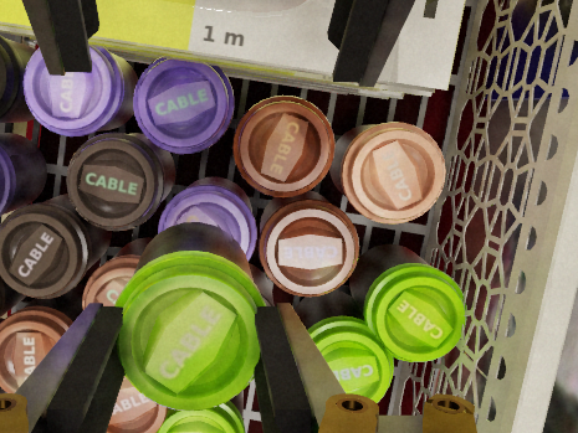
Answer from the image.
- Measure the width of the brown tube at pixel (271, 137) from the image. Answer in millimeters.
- 52 mm.
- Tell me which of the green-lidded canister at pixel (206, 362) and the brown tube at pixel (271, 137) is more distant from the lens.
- The brown tube.
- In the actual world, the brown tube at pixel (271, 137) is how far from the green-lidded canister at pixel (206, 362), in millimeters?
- 141 mm.
